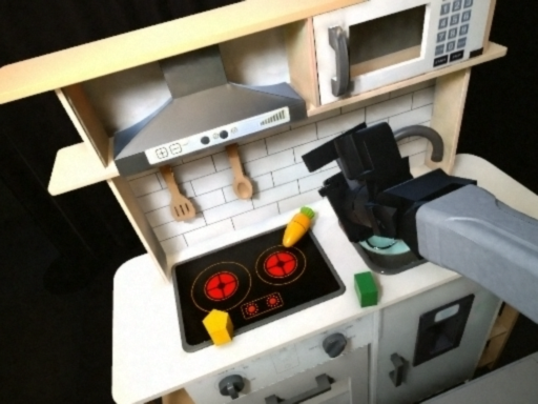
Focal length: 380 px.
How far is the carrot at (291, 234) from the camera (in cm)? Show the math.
True size ≈ 4.8 cm
Endpoints: (283, 244), (300, 224)
Size in the image = √((300 − 283)² + (244 − 224)²) = 26 px
Distance from the camera = focal length × true size / size in the image = 380 × 4.8 / 26 = 70.2 cm
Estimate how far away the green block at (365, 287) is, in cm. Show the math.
True size ≈ 5.4 cm
Endpoints: (360, 272), (371, 306)
Size in the image = √((371 − 360)² + (306 − 272)²) = 36 px
Distance from the camera = focal length × true size / size in the image = 380 × 5.4 / 36 = 57.0 cm
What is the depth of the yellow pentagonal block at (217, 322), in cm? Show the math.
True size ≈ 5.4 cm
Endpoints: (212, 311), (227, 342)
Size in the image = √((227 − 212)² + (342 − 311)²) = 34 px
Distance from the camera = focal length × true size / size in the image = 380 × 5.4 / 34 = 60.4 cm
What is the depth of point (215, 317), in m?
0.570
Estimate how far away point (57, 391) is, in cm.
117.1
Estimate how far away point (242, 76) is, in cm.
59.9
